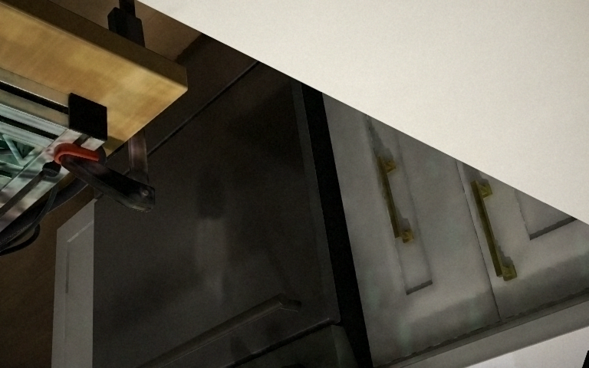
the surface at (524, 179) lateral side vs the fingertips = right
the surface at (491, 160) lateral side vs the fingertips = right
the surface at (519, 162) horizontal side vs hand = right
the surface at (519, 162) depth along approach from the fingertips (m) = 0.288
